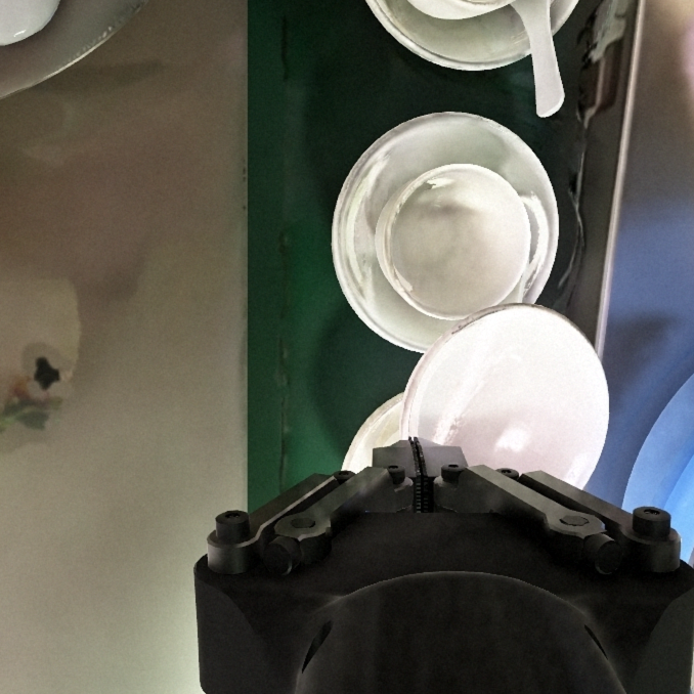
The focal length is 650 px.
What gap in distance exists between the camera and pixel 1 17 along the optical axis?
0.176m

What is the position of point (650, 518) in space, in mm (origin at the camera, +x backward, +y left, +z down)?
(-115, -54, 31)

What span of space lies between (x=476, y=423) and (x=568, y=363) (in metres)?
0.043

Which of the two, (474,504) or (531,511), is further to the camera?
(474,504)

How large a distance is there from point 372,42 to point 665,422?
24.4 centimetres

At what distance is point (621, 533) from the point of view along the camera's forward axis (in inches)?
4.67

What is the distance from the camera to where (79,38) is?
0.186 metres

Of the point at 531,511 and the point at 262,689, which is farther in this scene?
the point at 531,511

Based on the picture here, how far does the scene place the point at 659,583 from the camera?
11.2 centimetres

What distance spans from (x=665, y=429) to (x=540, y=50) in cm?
19.1

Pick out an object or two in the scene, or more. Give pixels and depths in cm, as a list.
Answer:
- spoon [544, 54]: 28.7 cm
- cup [454, 261]: 34.8 cm

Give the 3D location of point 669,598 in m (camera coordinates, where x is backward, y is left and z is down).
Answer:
(-0.108, -0.054, 0.042)

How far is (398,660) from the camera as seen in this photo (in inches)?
2.98

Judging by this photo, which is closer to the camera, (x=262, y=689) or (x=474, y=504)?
(x=262, y=689)

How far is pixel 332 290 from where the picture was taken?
14.02 inches

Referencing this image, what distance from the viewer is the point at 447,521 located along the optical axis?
0.139 metres

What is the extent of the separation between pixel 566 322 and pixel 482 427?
0.183 feet

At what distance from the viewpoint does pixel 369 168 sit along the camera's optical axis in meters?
0.313
